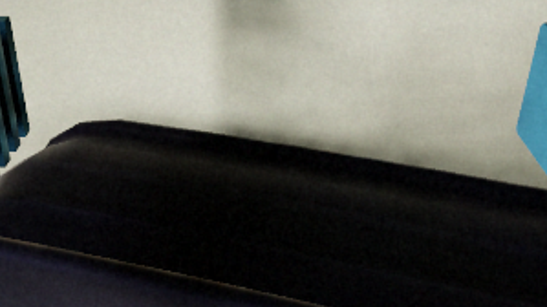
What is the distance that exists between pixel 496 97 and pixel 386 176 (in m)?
0.024

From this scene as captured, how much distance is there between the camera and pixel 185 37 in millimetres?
128

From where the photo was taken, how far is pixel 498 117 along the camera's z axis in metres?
0.120

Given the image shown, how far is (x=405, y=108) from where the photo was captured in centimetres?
12.4

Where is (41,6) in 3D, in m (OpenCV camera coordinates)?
(-0.047, -0.030, 0.132)

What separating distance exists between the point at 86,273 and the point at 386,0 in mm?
68

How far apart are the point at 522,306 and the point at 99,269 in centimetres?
5.8

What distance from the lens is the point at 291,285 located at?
0.305ft

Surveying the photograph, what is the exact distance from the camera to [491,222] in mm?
108

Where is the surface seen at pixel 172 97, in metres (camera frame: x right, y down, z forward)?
(-0.021, -0.011, 0.134)

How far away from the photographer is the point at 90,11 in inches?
5.12

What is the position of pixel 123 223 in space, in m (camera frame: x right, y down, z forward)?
(-0.023, 0.011, 0.102)

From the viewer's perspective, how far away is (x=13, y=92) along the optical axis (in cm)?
8.4

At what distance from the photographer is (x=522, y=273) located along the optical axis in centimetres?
9.7

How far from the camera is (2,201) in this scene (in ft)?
0.354
